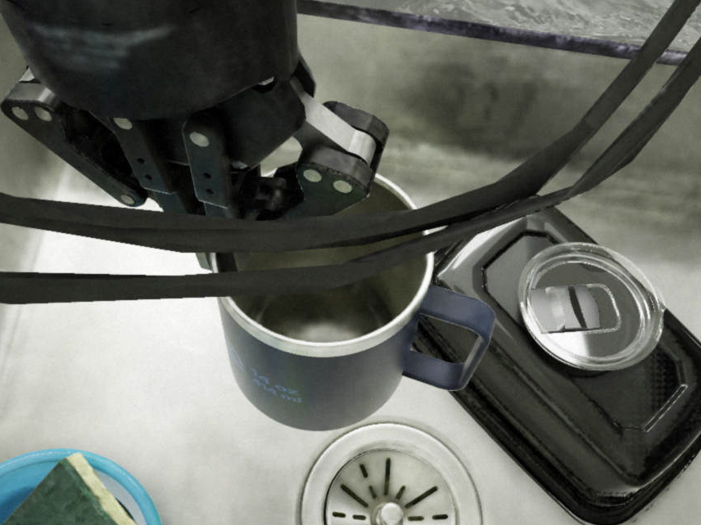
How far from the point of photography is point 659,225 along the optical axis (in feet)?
1.828

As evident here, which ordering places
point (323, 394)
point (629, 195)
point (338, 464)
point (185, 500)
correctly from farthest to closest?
point (629, 195), point (338, 464), point (185, 500), point (323, 394)

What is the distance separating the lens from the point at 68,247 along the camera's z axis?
1.562 feet

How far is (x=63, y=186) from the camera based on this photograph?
494 millimetres

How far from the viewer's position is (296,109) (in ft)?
0.647

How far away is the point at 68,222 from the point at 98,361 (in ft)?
1.040

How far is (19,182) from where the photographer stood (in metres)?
0.459

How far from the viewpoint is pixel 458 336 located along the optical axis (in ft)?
1.510

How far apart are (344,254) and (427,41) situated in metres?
0.179

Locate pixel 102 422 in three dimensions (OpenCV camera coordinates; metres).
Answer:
(-0.153, 0.099, 0.430)

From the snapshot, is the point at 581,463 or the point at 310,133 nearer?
the point at 310,133

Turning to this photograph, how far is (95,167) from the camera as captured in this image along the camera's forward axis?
0.803 feet

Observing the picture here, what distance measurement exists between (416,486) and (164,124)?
33.0cm

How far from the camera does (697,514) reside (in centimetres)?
46.6

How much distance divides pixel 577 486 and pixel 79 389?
0.320 m

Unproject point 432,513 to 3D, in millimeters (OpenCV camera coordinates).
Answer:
(53, 162, 458)

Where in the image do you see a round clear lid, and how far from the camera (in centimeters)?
[586,312], 44.8 centimeters

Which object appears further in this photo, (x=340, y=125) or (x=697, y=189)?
(x=697, y=189)
